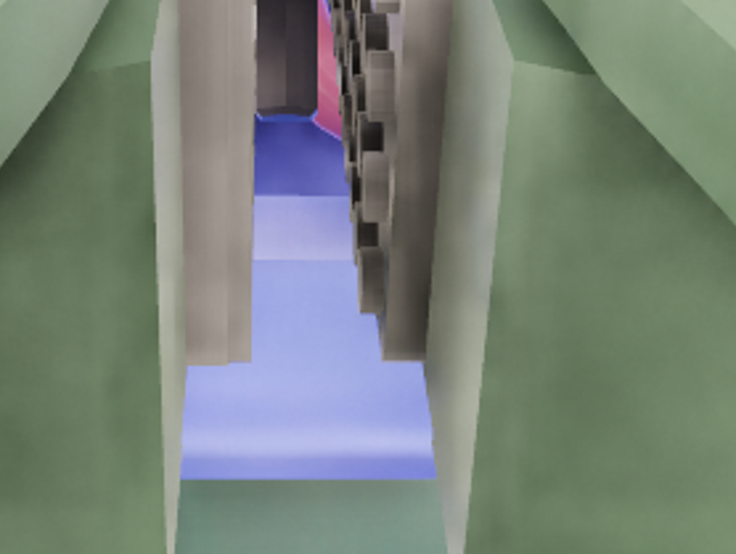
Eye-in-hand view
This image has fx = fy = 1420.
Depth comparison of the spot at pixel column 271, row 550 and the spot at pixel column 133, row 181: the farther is the spot at pixel column 271, row 550.
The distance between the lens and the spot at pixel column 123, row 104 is 1.7 inches.
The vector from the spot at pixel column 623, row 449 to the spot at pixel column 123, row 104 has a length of 0.8 inches.
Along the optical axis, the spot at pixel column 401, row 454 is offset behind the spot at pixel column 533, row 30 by 2.7 inches.
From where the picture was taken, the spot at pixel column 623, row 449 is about 2.0 inches away.
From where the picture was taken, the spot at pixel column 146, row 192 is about 1.8 inches away.
